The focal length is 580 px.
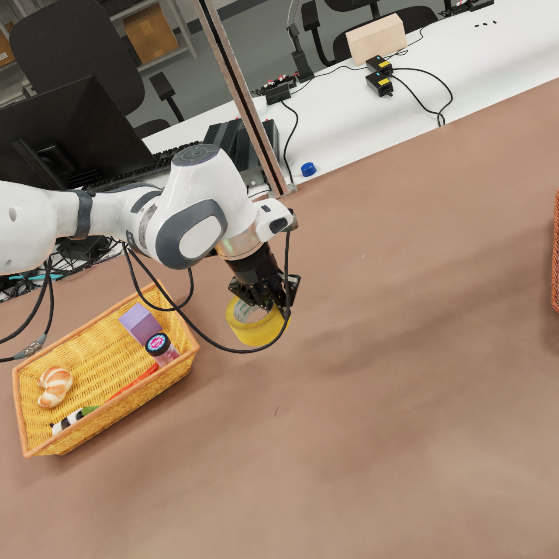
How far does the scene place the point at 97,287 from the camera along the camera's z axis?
1561 mm

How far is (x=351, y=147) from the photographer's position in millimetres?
1623

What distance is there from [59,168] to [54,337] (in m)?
0.523

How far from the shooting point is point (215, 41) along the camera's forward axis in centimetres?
125.7

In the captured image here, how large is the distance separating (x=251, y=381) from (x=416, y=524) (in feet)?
1.385

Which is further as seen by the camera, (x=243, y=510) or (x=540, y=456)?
(x=243, y=510)

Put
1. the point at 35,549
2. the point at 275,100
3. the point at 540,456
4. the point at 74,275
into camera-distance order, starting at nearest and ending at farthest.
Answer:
the point at 540,456
the point at 35,549
the point at 74,275
the point at 275,100

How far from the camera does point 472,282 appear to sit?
112.8 centimetres

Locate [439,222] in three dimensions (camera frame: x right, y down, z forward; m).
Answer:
(0.354, -0.125, 1.274)

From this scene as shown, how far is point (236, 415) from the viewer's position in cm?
110.2

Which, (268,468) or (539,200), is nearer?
(268,468)

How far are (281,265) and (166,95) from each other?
4.781 feet

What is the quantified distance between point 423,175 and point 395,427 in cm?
68.5

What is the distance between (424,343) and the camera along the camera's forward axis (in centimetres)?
106.7

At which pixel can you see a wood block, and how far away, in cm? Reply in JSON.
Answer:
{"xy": [381, 38], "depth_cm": 189.4}

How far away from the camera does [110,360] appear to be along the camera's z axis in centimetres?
132.6

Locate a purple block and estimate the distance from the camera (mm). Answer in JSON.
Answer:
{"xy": [143, 328], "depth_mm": 1299}

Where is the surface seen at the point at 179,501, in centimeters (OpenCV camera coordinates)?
(-17.6, 39.0, 101.7)

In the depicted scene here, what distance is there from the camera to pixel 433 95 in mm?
1661
